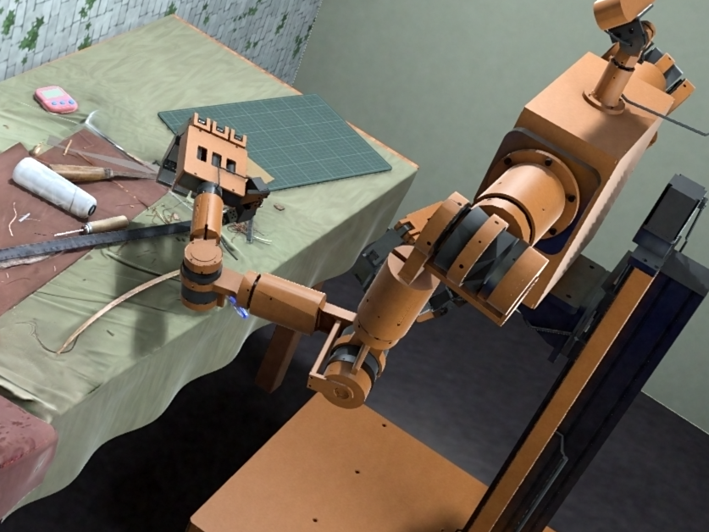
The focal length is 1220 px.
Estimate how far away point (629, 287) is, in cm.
191.9
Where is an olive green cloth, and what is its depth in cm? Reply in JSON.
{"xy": [102, 76], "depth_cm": 266.0}
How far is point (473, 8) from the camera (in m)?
3.45
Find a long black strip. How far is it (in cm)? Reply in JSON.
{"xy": [32, 247], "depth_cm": 214.9}
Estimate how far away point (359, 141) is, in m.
2.75
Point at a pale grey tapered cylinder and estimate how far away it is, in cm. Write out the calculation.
Pixel: (80, 207)
Edges: (16, 166), (94, 210)
Apparent span = √((94 - 16)² + (210 - 166)²) = 90 px
Actual span ≈ 16.5 cm
Distance from the camera = focal length × actual span / apparent span = 1220 × 16.5 / 90 = 223.7 cm
